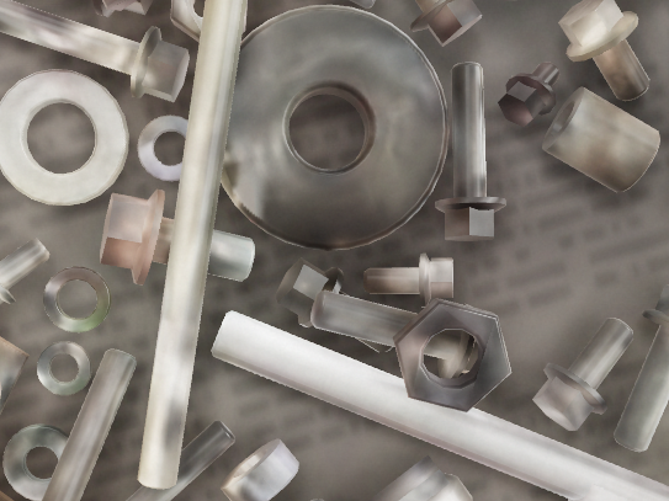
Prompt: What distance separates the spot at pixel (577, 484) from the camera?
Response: about 155 millimetres

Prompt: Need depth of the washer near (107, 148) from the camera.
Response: about 153 millimetres

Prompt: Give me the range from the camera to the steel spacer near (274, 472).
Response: about 149 millimetres

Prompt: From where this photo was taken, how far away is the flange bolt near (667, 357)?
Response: about 156 millimetres

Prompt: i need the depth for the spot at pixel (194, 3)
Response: about 156 millimetres

